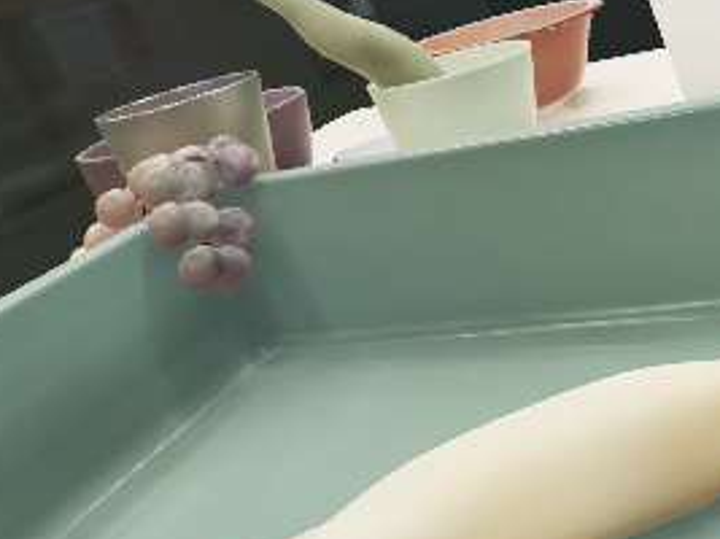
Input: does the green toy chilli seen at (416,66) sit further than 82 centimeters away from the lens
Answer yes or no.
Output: no
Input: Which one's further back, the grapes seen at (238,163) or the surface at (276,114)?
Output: the surface at (276,114)
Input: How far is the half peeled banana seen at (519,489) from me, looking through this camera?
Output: around 21.0 centimeters
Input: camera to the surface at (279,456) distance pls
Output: around 32.2 centimeters
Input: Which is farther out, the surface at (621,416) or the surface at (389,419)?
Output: the surface at (389,419)
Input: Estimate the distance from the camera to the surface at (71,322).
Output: around 34.1 centimeters
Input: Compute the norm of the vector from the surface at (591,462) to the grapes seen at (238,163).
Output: around 21.8 centimeters
